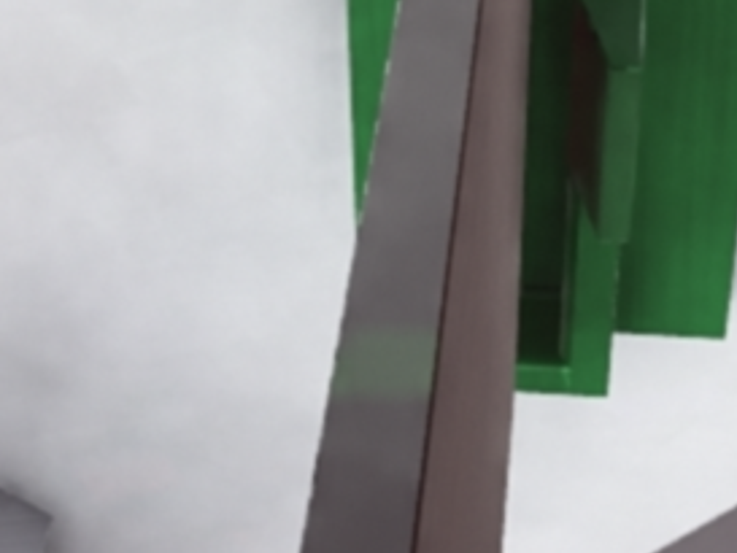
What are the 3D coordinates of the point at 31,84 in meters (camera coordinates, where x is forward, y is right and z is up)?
(0.249, -0.042, 0.024)

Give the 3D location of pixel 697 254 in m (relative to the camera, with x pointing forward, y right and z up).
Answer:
(0.243, 0.041, 0.003)

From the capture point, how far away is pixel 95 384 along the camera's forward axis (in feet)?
0.931

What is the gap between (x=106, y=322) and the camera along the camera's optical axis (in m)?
0.275

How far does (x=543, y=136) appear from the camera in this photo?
237 millimetres

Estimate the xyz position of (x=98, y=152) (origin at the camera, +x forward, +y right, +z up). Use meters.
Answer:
(0.255, -0.035, 0.016)

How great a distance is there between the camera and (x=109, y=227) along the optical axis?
26.4cm

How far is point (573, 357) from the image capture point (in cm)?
24.1

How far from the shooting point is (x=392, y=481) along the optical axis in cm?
7.0

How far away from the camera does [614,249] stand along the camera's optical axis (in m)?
0.229

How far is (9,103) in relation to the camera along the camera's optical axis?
0.826 feet

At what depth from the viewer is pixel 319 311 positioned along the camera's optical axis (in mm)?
269
